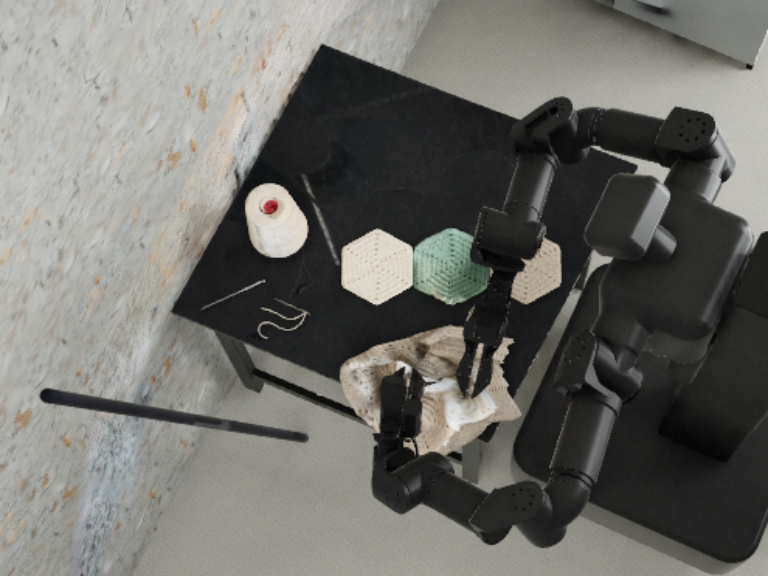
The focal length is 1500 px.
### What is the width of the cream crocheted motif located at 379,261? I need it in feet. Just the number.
0.5

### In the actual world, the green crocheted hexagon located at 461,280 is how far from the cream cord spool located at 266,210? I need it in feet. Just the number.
1.5

